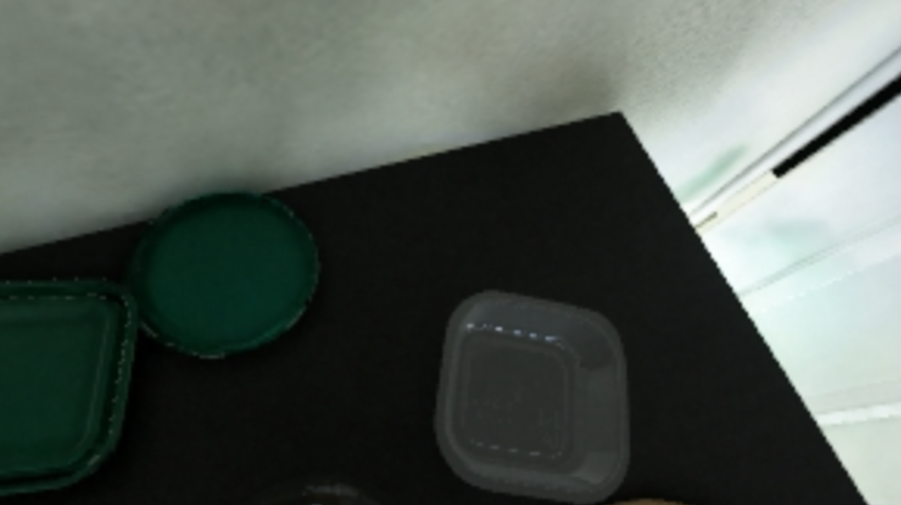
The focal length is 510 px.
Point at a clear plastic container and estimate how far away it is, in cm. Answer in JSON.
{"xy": [519, 375], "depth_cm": 26.7}
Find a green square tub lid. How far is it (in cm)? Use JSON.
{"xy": [45, 425], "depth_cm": 21.7}
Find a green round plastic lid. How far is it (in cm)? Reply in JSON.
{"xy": [266, 260], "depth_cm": 26.7}
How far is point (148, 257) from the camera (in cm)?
25.6
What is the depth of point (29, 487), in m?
0.202
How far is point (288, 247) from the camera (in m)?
0.272
